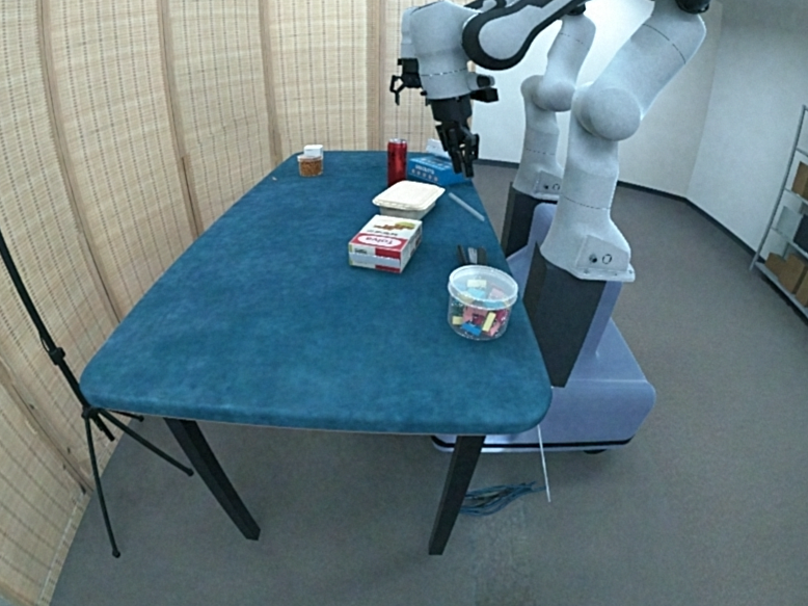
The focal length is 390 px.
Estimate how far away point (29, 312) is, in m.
0.643
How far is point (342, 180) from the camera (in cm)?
114.9
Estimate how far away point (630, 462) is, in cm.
121.3
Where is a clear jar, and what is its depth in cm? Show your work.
Location: (461, 323)
Opposite edges: (448, 312), (507, 322)
Size in pixels = sqrt((507 - 448)^2 + (322 - 312)^2) = 60 px
Real size ≈ 8.9 cm
Distance from the camera = focal length * real size / size in pixels = 390 * 8.9 / 60 = 57.9 cm
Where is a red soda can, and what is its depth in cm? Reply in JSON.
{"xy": [395, 168], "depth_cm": 101.7}
